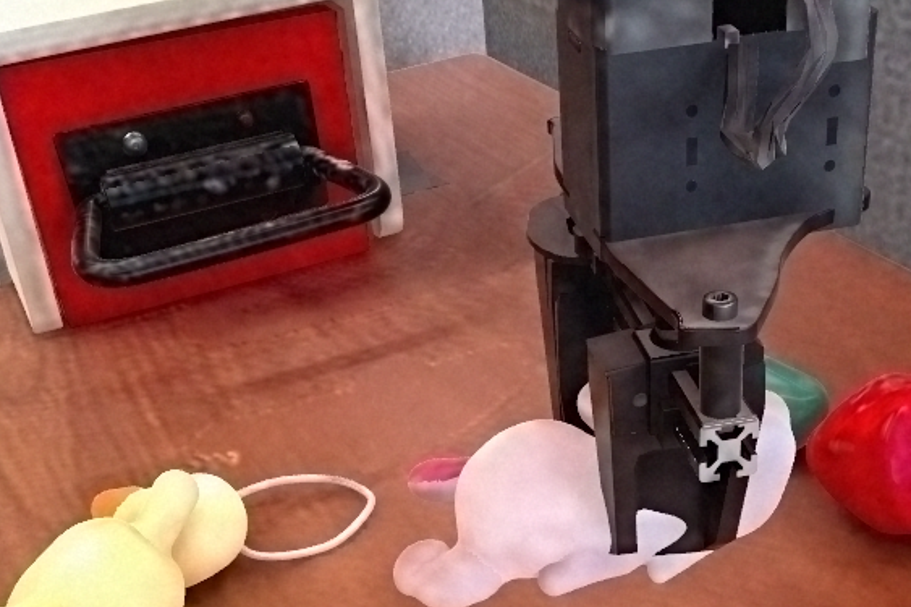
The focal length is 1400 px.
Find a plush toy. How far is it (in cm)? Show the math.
Pixel: (546, 483)
Edge pixels: (534, 421), (557, 595)
Apparent size = sqrt((557 - 534)**2 + (595 - 421)**2) = 176 px
True size ~ 3.4 cm
Depth = focal length * true size / apparent size = 1400 * 3.4 / 176 = 27.0 cm
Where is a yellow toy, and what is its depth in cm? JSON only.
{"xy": [143, 557], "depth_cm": 31.0}
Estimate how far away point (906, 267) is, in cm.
47.9
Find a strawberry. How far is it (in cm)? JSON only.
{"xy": [879, 468], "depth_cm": 31.9}
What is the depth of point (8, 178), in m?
0.440
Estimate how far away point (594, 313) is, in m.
0.276
